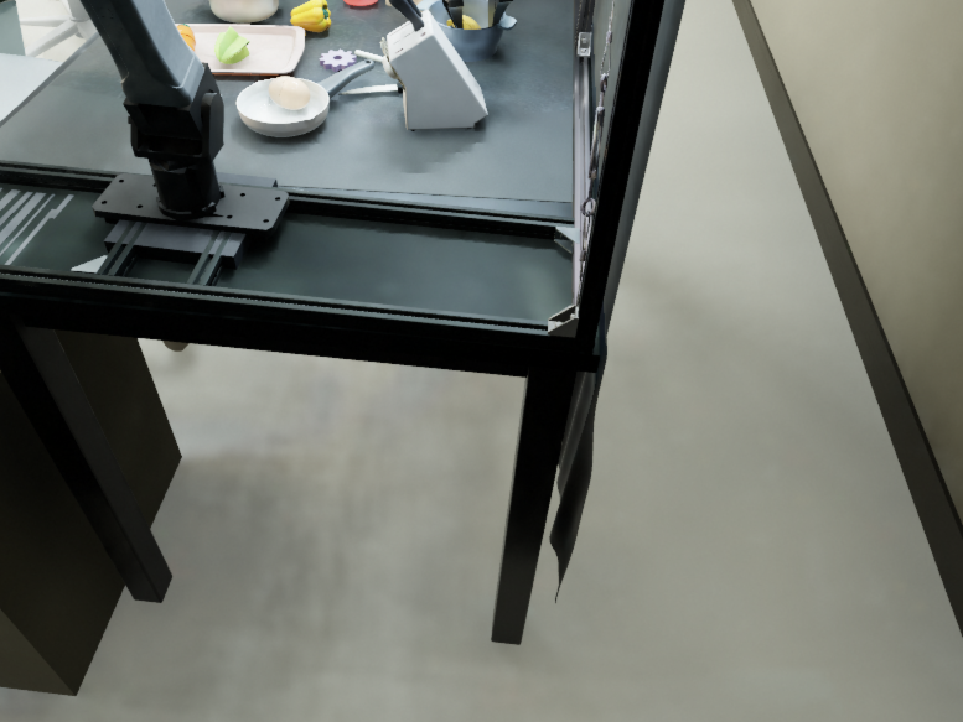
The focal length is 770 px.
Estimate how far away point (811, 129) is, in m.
2.258
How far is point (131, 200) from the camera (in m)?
0.837
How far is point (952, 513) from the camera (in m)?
1.381
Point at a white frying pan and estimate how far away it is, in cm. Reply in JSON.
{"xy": [257, 112], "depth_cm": 102.7}
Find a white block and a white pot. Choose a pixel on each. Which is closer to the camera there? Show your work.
White block: pixel (446, 76), depth ~ 96.2 cm
White pot: pixel (226, 10), depth ~ 120.1 cm
Depths: 96.2 < 120.1
Closer to the camera: white block
